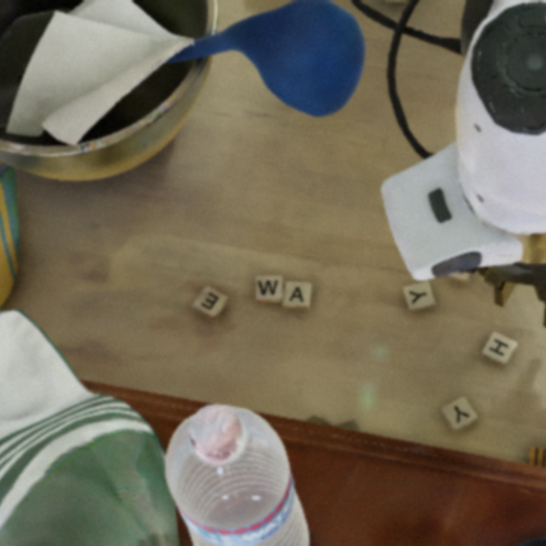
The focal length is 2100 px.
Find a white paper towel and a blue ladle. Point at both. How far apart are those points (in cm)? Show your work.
White paper towel: at (65, 75), depth ≈ 145.9 cm
Blue ladle: at (311, 56), depth ≈ 137.4 cm
Difference in the image plane ≈ 17.7 cm
Depth difference = 145.9 − 137.4 = 8.5 cm
Distance = √(difference in the image plane² + depth difference²) = √(17.7² + 8.5²) = 19.6 cm
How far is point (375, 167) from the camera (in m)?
1.531
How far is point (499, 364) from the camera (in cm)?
146.5
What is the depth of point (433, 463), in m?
1.274
